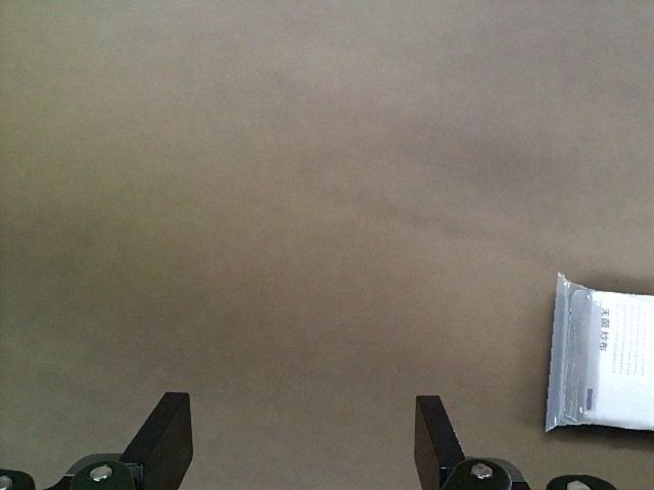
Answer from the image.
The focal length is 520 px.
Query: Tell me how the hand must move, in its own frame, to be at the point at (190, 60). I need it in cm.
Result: Left 8.7 cm, then up 14.8 cm, then forward 20.6 cm
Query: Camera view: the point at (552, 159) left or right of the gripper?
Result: Right
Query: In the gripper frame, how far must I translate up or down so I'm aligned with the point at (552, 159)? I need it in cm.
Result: Up 8.3 cm
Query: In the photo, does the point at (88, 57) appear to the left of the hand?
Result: Yes
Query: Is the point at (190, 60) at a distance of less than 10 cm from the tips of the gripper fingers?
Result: No
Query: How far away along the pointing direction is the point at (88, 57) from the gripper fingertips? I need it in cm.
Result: Roughly 20.6 cm
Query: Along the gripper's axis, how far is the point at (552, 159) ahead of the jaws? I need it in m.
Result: Roughly 0.192 m
